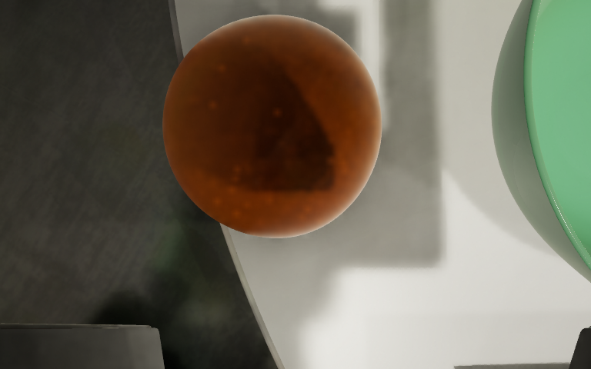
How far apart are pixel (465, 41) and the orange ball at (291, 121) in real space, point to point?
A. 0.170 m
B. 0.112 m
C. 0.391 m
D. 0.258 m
B
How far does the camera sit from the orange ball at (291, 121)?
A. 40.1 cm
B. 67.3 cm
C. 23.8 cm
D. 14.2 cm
D
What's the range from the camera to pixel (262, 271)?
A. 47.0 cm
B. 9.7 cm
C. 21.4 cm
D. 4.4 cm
C
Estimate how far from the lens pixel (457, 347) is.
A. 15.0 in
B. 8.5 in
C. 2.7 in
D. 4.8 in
B
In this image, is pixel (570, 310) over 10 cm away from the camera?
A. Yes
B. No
A
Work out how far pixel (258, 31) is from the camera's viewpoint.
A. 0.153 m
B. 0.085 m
A
